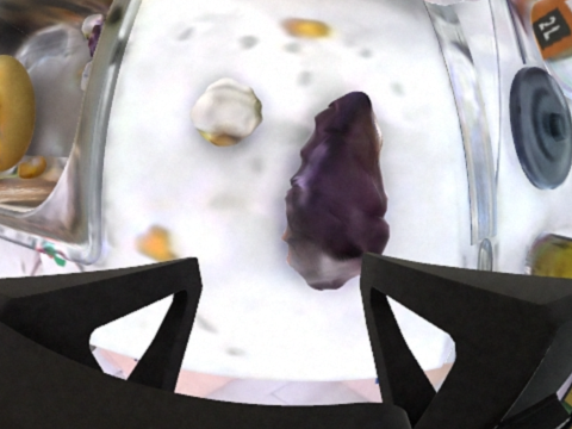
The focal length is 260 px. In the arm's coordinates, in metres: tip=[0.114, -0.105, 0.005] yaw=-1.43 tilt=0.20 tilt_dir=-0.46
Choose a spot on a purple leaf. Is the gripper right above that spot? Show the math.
Purple leaf: at (324, 182)
Spot straight below the gripper: (272, 224)
Error right in the image: about 0.029 m
Error up in the image: about 0.031 m
Image right, in the arm's axes = (cos(yaw), sin(yaw)) = (cos(-1.43), sin(-1.43)) = (0.140, -0.990)
Image up, in the arm's axes = (-sin(yaw), cos(yaw)) = (0.990, 0.140)
Move = error right * image right + error up * image up = 0.029 * (0.140, -0.990) + 0.031 * (0.990, 0.140) = (0.035, -0.024) m
Target = tip + move = (0.114, -0.105) + (0.035, -0.024) = (0.149, -0.129) m
Distance to move = sqrt(0.035^2 + (-0.024)^2) = 0.042 m
Lined up (within 0.02 m)? 0.042 >= 0.02, so no
